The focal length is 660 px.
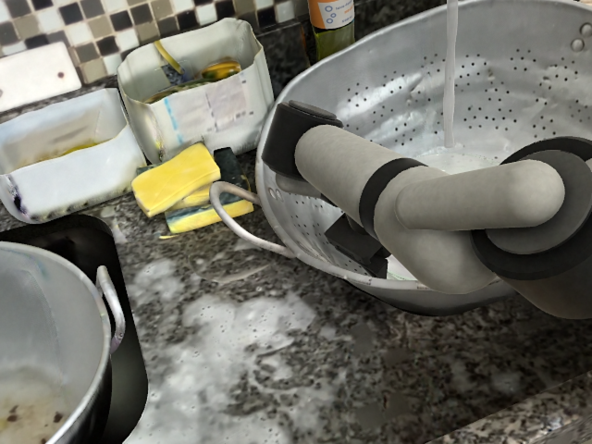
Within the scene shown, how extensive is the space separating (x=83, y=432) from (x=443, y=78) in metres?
0.663

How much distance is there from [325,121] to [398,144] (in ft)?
1.411

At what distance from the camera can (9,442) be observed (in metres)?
0.841

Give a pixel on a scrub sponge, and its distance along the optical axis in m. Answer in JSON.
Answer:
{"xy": [196, 212], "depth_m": 0.800}

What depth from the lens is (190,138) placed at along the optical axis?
32.95 inches

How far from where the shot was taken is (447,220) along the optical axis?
38.0 cm

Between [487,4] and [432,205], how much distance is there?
59.7 centimetres

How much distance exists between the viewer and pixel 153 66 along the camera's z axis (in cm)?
89.7

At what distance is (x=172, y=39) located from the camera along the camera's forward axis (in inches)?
34.79

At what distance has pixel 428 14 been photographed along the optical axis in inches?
35.48

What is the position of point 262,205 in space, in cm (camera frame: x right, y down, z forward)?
(-3.9, -1.9, 75.9)

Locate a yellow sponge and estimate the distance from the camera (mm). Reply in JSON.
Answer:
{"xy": [148, 192], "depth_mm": 789}

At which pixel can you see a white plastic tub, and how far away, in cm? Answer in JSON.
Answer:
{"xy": [26, 173], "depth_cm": 79.0}

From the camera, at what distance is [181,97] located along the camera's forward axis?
795mm

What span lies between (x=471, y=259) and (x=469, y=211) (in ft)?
0.140

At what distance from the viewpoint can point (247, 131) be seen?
86.4 centimetres

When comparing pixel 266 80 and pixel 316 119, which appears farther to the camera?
pixel 266 80

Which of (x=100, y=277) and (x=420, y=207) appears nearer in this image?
(x=420, y=207)

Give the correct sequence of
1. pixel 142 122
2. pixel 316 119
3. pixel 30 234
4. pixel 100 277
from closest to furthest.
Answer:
pixel 316 119, pixel 100 277, pixel 142 122, pixel 30 234

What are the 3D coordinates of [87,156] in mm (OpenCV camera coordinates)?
(-255, -80, 806)
